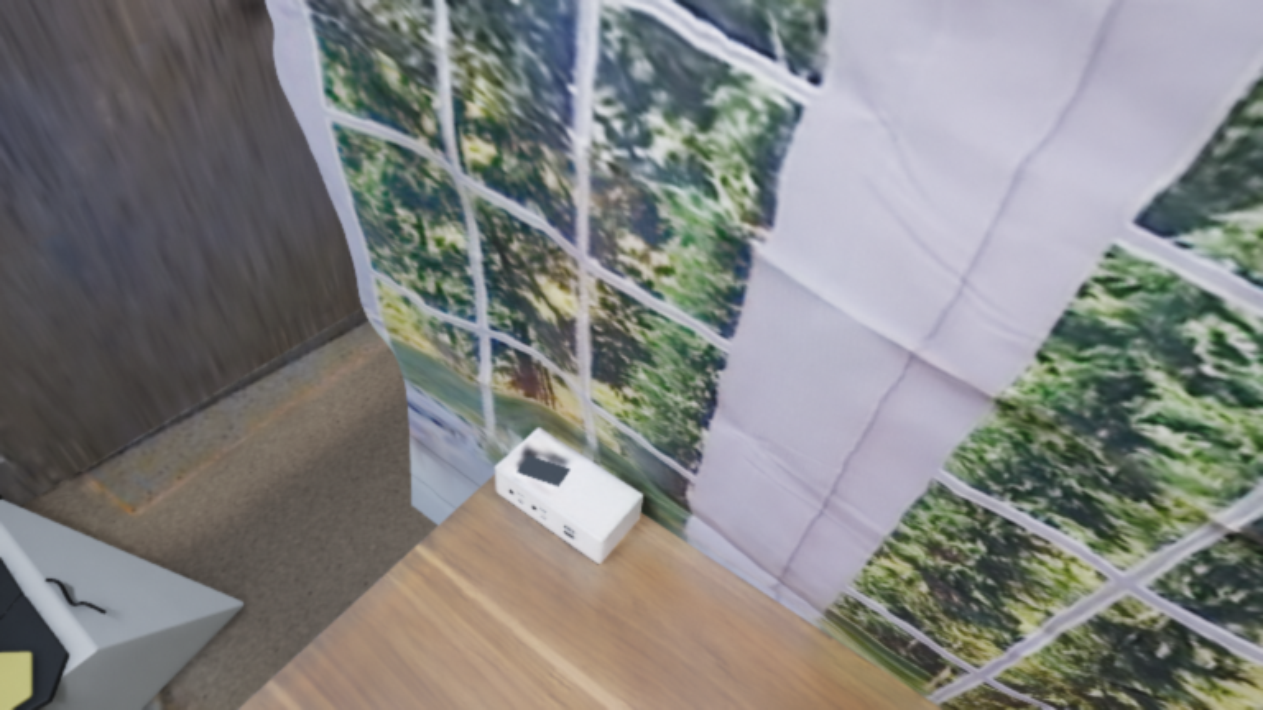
Can you estimate how wide the white small box @ (581, 488) actually is?
[A] 3.2 inches
[B] 5.7 inches
-> [A]
what is distance of the white small box @ (581, 488) to the camera
[A] 30.6 inches
[B] 47.2 inches
-> [A]
The white small box @ (581, 488) — how long is it?
[A] 5.7 inches
[B] 3.2 inches
-> [A]
